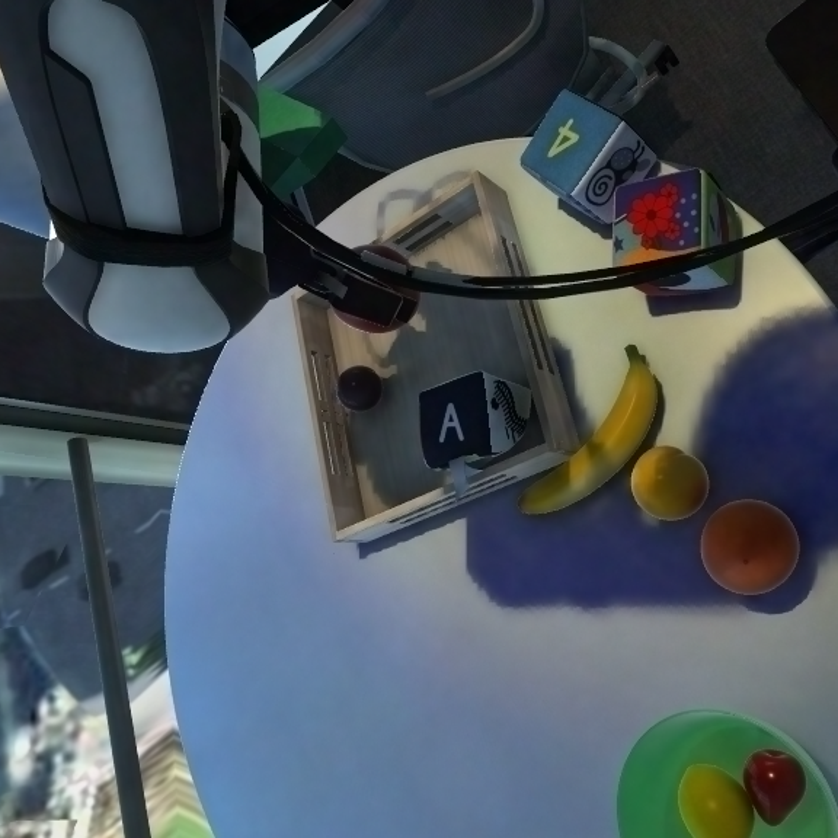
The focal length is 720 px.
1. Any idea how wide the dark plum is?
About 49 mm, judging by the image.
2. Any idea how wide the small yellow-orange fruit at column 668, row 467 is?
About 61 mm, judging by the image.
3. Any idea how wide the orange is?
About 67 mm, judging by the image.
